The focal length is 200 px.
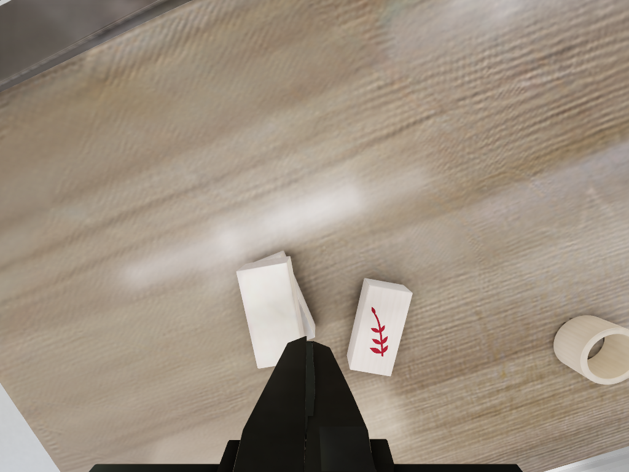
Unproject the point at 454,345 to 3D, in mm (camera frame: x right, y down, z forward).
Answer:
(103, 81, 150)

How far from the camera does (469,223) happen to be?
0.138 m

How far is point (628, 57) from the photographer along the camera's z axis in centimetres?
12.3

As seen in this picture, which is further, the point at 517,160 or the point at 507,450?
the point at 507,450

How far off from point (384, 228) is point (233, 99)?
0.418ft

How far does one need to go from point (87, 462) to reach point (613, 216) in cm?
43.4

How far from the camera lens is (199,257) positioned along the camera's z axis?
141 millimetres

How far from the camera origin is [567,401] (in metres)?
0.156

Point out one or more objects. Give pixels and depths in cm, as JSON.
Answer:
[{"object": "wooden ring", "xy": [597, 367], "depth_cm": 14.4}, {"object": "wooden cuboid", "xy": [376, 346], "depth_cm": 13.4}]

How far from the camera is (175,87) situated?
127 mm

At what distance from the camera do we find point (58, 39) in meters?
0.119

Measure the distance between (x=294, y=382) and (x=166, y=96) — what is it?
17.1 centimetres

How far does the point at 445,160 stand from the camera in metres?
0.132

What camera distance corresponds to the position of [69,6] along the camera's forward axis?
0.382 feet

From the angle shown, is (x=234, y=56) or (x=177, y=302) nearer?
(x=234, y=56)

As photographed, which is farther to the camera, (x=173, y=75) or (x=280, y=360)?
(x=173, y=75)

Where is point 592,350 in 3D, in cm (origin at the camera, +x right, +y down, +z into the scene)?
(20.6, 8.4, 15.0)

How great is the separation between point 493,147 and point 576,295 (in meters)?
0.123
